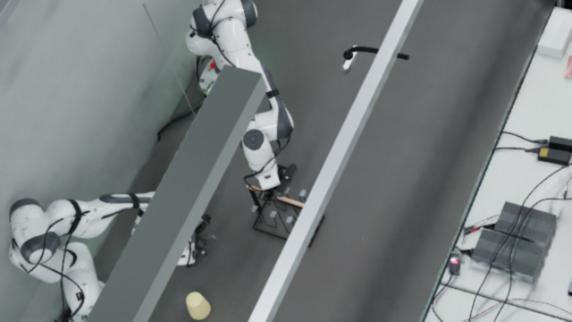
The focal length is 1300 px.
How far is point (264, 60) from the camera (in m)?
4.980
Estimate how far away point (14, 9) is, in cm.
388.7
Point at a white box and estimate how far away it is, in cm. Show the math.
Location: (552, 44)
Edges: (547, 57), (567, 11)
Span in pixels = √((567 - 547)² + (57 - 11)²) = 50 px
Physical span ≈ 18.4 cm
Depth = focal length × physical span / span in pixels = 1300 × 18.4 / 50 = 478.4 cm
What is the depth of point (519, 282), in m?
4.274
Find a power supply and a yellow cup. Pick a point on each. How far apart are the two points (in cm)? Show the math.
Power supply: at (542, 231), depth ≈ 429.2 cm
Yellow cup: at (197, 309), depth ≈ 438.0 cm
Gap across the image ≈ 117.2 cm
Depth gap = 438.0 - 429.2 = 8.8 cm
Distance = √(gap across the image² + depth gap²) = √(117.2² + 8.8²) = 117.5 cm
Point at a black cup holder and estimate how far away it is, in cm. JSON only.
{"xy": [256, 203], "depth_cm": 455.2}
